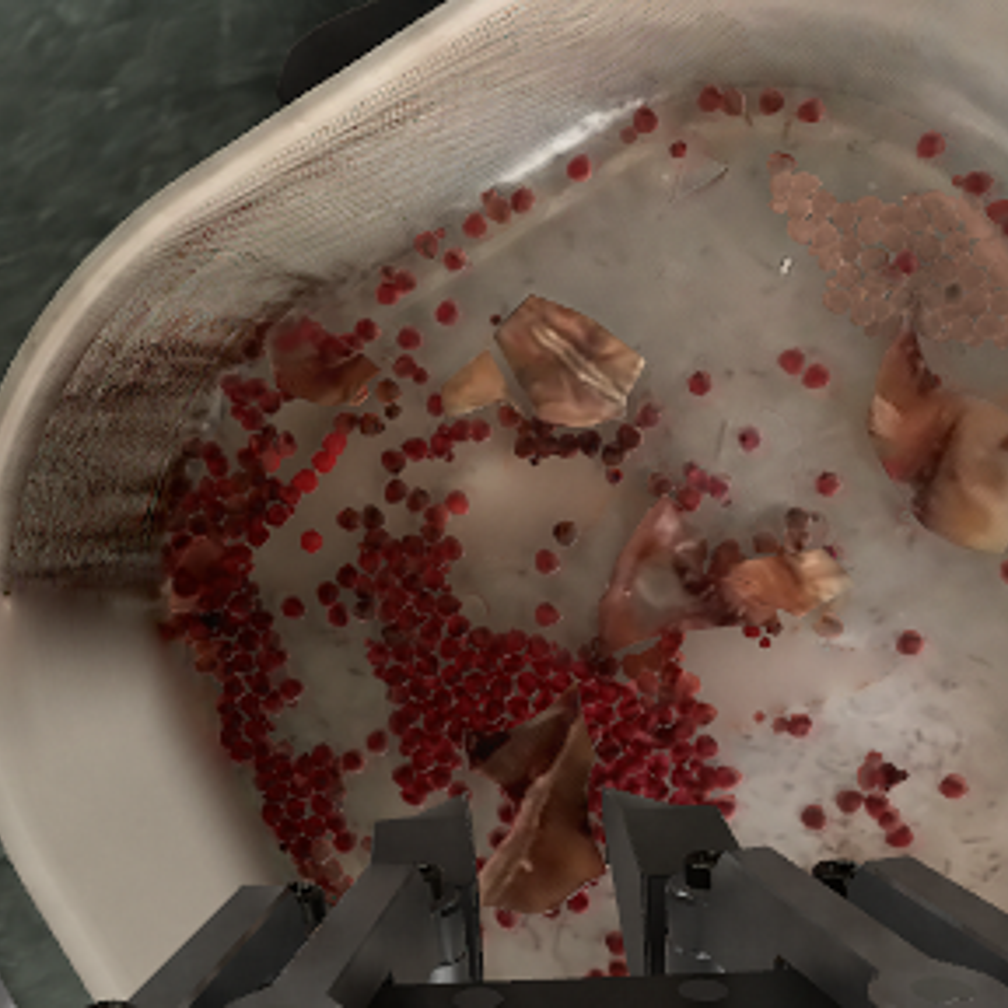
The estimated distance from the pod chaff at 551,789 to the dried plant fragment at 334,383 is 9.6cm.
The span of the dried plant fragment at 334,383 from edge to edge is 1.3cm.
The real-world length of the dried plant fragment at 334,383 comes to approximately 2.0cm.
